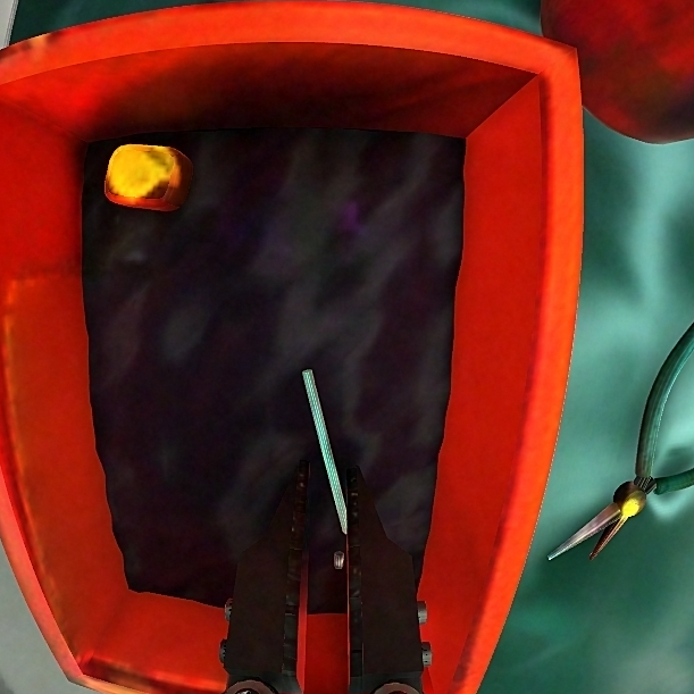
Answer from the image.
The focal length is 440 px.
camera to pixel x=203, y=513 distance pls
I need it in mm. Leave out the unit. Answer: 126
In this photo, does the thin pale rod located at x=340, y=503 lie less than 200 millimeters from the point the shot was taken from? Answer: Yes
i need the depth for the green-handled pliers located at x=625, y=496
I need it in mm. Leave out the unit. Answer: 137
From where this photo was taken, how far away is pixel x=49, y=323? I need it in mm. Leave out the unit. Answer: 99
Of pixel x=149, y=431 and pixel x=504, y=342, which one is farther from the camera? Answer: pixel x=149, y=431
